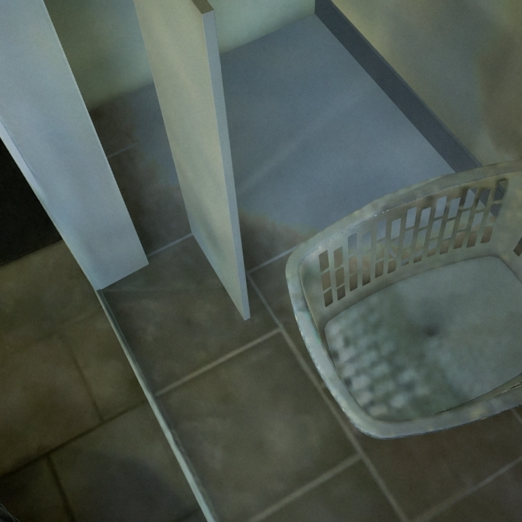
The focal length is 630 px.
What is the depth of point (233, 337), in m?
1.34
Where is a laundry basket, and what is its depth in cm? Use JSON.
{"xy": [402, 340], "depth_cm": 132.5}
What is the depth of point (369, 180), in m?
1.52
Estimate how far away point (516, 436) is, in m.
1.23
